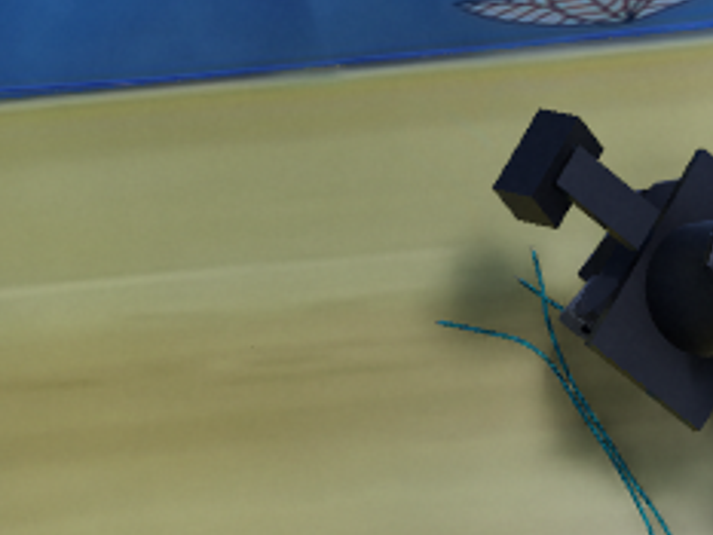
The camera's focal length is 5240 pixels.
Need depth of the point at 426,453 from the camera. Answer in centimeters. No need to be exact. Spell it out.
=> Two hundred thirty-two centimetres.
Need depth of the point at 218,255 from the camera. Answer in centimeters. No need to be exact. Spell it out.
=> Two hundred thirty-six centimetres.
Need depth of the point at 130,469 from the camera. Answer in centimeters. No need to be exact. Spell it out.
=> Two hundred thirty-three centimetres.
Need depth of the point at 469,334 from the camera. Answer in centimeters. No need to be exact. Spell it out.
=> Two hundred thirty-four centimetres.
